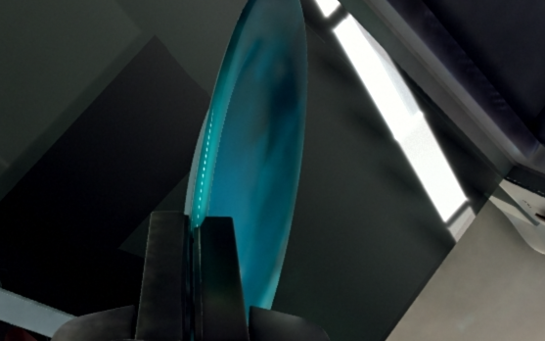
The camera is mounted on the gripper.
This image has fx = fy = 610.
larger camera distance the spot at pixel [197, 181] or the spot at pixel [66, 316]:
the spot at pixel [66, 316]
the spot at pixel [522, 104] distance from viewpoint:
277 millimeters
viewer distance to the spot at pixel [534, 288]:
415 millimeters
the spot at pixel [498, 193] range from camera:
326 millimeters
